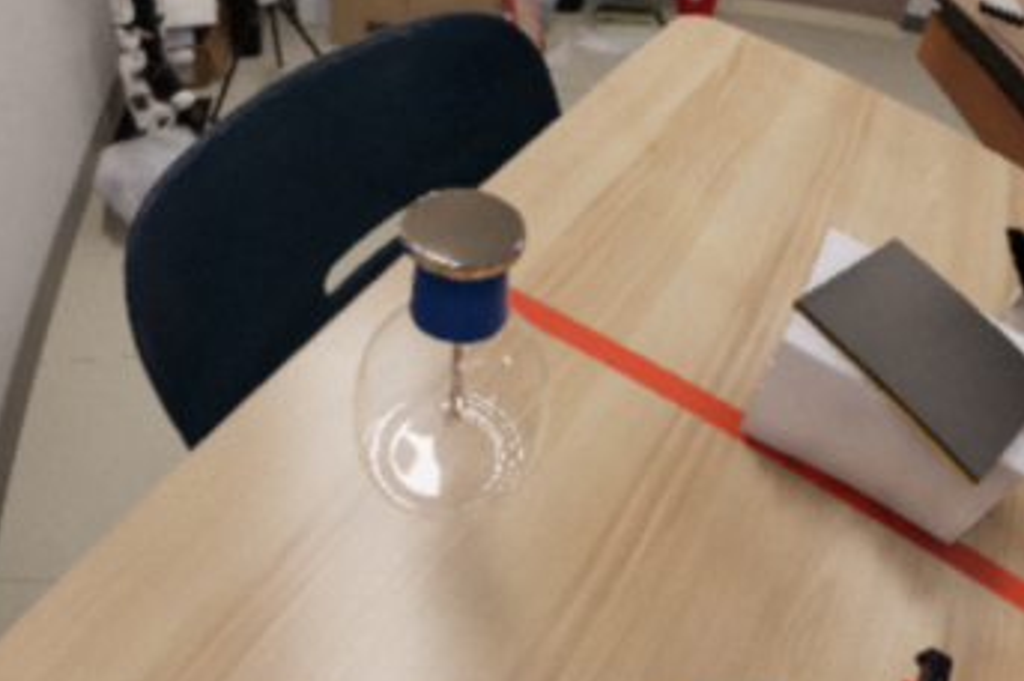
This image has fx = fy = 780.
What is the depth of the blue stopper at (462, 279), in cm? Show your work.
True size ≈ 6.1 cm
Edge pixels: (462, 188), (462, 342)
Size in the image = 342 − 188 = 154 px
Distance = focal length × true size / size in the image = 780 × 6.1 / 154 = 30.9 cm
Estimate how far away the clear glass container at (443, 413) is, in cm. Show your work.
True size ≈ 8.9 cm
Edge pixels: (352, 408), (549, 419)
Size in the image = √((549 − 352)² + (419 − 408)²) = 197 px
Distance = focal length × true size / size in the image = 780 × 8.9 / 197 = 35.2 cm
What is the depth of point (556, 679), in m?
0.336
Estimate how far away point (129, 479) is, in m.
1.251
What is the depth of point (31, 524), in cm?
118.9
